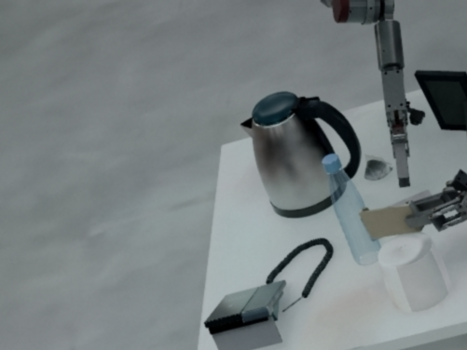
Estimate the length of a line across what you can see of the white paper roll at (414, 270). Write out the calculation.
Real size ≈ 10.9 cm
Opposite edges: (384, 282), (442, 261)
Size in pixels = √((442 - 384)² + (282 - 261)²) = 62 px
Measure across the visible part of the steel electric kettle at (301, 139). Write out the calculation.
Real size ≈ 24.3 cm
Opposite edges: (282, 91), (329, 207)
Size in pixels = √((329 - 282)² + (207 - 91)²) = 125 px
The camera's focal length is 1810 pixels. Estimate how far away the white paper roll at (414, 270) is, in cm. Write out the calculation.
Distance = focal length · real size / size in pixels = 1810 · 10.9 / 62 = 318.2 cm
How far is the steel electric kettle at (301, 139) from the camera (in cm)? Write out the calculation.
Distance = focal length · real size / size in pixels = 1810 · 24.3 / 125 = 351.9 cm
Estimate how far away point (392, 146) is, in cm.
347.3
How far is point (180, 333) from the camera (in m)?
4.761
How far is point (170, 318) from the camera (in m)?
4.832
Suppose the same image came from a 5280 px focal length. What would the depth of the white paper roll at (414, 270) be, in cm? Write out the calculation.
Distance = focal length · real size / size in pixels = 5280 · 10.9 / 62 = 928.3 cm
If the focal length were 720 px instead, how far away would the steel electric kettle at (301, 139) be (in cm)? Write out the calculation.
Distance = focal length · real size / size in pixels = 720 · 24.3 / 125 = 140.0 cm
